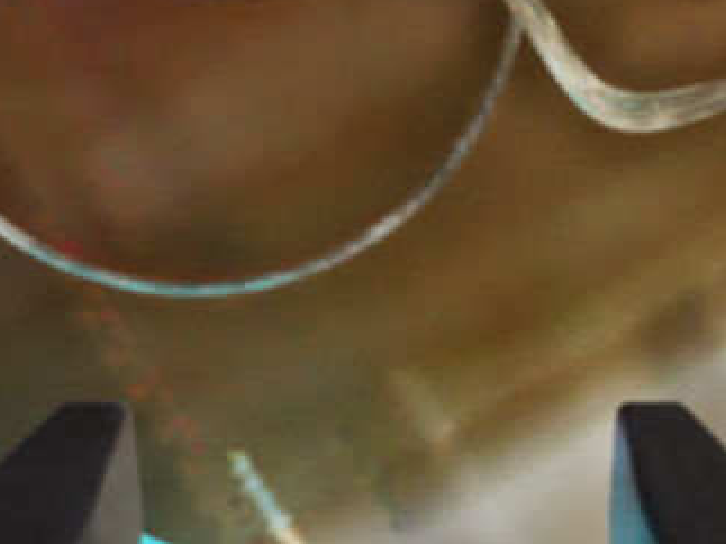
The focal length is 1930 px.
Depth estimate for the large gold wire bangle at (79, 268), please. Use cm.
26.2 cm
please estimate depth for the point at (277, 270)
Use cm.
26.2 cm
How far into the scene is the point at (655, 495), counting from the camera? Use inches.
4.2 in
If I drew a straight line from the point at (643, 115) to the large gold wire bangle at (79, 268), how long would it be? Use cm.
7.9 cm
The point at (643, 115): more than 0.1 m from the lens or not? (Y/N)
Y
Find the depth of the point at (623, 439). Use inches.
4.6 in
